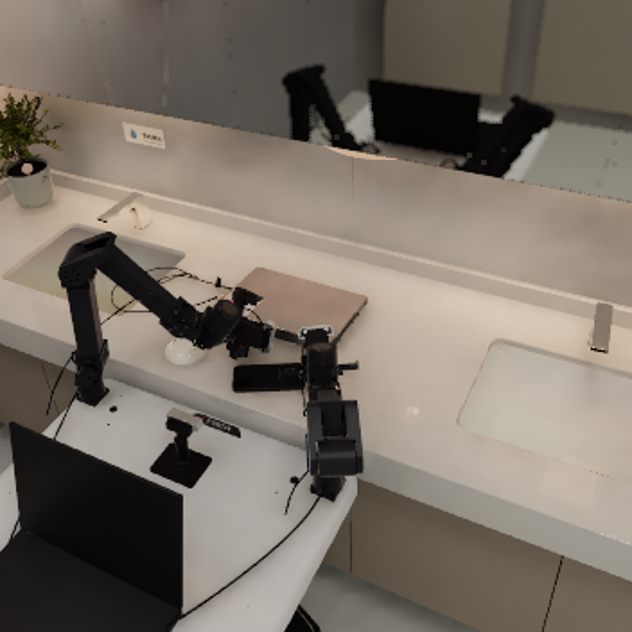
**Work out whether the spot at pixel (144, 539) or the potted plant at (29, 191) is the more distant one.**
The potted plant at (29, 191).

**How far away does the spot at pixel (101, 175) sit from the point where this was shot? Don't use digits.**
Eight feet.

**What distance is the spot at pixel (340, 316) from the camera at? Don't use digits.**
Six feet.

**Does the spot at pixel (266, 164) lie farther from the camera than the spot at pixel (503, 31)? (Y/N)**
Y.

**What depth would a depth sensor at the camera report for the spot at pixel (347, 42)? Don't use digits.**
Five feet.

